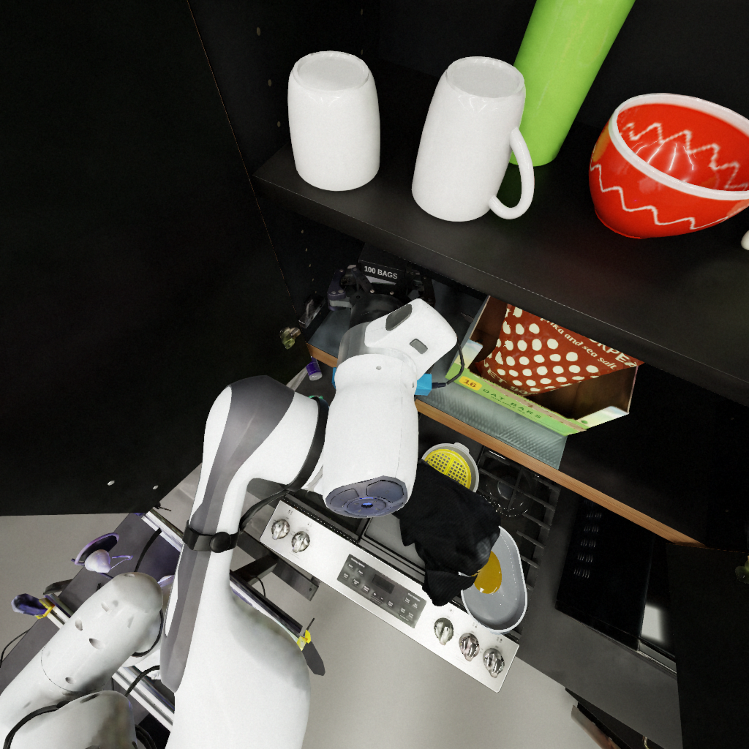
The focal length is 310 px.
Q: Any idea how far the white mug at (336,120) is from the grate at (535,562)? Tell me briefly.
A: Roughly 1.095 meters.
Q: I'm wondering whether the white mug at (336,120) is less wide than 0.2 meters. Return a boolean.
A: true
Q: Which object, the white mug at (336,120) or the grate at (535,562), has more distance to the camera? Tell me briefly.
A: The grate is deeper.
Q: What is the depth value of the red bowl at (633,174)? Tell me briefly.
A: That's 0.229 meters.
Q: So how far away from us is the black cloth in this picture? Tell me briefly.
A: Estimated at 0.832 meters.
